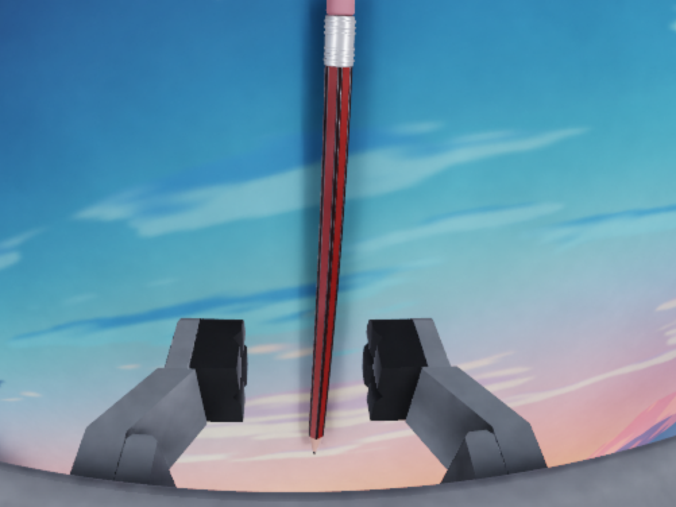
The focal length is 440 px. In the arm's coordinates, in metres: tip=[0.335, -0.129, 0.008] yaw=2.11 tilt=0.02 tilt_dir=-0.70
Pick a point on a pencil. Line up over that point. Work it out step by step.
Pencil: at (328, 229)
Where the gripper would land: (303, 249)
Gap right in the picture ≈ 0.007 m
Gap up in the picture ≈ 0.011 m
Picture right, in the arm's axes = (cos(yaw), sin(yaw)) = (cos(2.11), sin(2.11)) = (-0.513, 0.858)
Picture up, in the arm's axes = (-sin(yaw), cos(yaw)) = (-0.858, -0.513)
Move = gap right × picture right + gap up × picture up = 0.007 × (-0.513, 0.858) + 0.011 × (-0.858, -0.513) = (-0.013, 0.000) m
New position = tip + move = (0.335, -0.129) + (-0.013, 0.000) = (0.322, -0.129) m
Distance to move = √((-0.013)² + 0.000²) = 0.013 m
Lined up before the move (within 0.02 m)? 0.013 < 0.02, so yes
